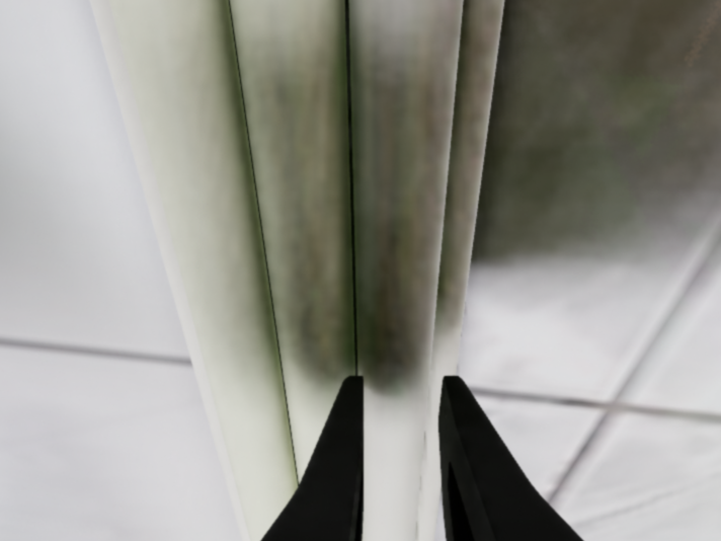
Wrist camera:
What's the z-distance of the cream plastic pole at pixel [213, 263] from the camera, in metres? Answer: 0.104 metres
What depth does the camera see the spot at [310, 253] at, in metres? Answer: 0.102 metres
If I'm looking through this camera, how far away is the spot at [312, 122], in metres? Answer: 0.087 metres
Between the cream plastic pole at pixel [213, 263] and the spot at [405, 424], what's the distance, in metres? Answer: 0.055 metres
Find the distance between the spot at [182, 67] and the camera. Answer in metres. Answer: 0.082 metres
